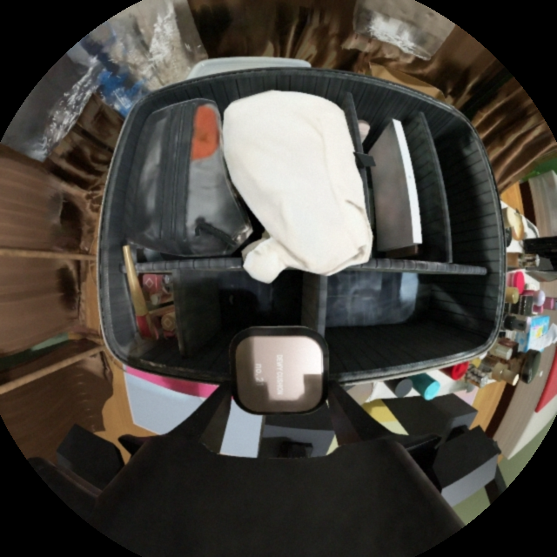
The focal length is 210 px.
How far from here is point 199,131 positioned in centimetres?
16.3

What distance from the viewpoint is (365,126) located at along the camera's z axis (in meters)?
0.230

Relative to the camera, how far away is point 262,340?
0.124m

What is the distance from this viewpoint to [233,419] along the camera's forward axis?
2.431 ft

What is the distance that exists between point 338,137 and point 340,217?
88 millimetres

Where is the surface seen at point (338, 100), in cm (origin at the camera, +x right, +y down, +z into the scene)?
(7.8, -23.0, 20.1)

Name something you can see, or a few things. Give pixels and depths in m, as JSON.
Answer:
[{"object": "slim palette", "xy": [403, 218], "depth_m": 0.229}, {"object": "cream cloth pouch", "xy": [324, 210], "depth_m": 0.161}, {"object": "square cushion compact", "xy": [263, 361], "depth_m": 0.122}, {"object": "dark grey pouch", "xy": [164, 203], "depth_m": 0.165}]

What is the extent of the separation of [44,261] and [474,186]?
131.4 cm

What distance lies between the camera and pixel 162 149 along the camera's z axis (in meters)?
0.164

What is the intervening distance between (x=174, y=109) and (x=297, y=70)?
0.147 meters

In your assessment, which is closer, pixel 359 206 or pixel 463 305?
pixel 359 206

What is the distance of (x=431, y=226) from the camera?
0.209 m

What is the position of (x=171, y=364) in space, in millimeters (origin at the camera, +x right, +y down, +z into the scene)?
(-102, 81, 173)

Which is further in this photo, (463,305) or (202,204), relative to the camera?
(463,305)

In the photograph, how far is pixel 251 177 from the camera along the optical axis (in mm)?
177

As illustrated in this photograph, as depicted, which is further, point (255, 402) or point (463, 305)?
point (463, 305)

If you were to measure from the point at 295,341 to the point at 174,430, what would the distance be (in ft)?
0.276

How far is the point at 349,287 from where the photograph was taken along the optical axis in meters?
0.314
